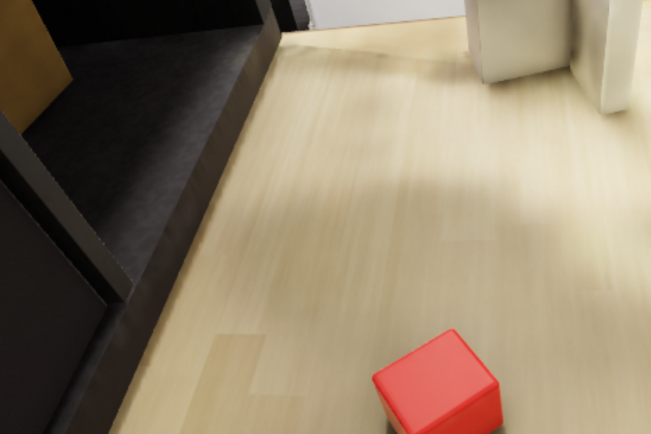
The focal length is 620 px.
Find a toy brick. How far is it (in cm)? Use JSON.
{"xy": [452, 395], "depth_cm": 31.6}
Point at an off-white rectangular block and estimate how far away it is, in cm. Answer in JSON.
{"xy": [508, 18], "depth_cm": 53.3}
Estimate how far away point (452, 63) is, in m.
0.612
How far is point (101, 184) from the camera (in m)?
0.495
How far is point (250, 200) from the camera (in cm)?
52.0
